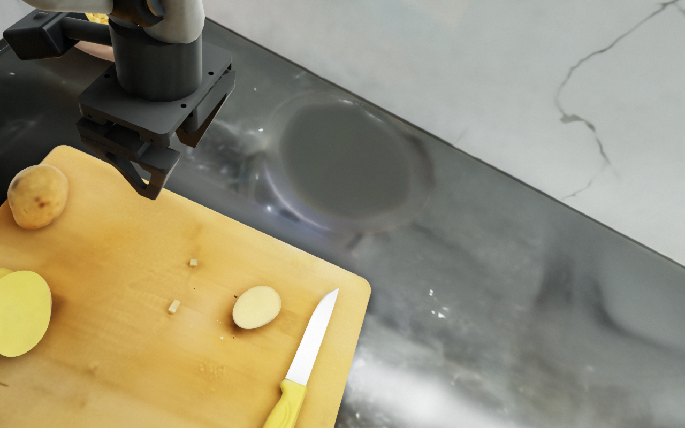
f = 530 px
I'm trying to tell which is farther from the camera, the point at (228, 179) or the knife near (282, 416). point at (228, 179)
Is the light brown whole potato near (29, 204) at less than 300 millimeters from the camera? No
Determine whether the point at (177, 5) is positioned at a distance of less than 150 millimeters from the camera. No
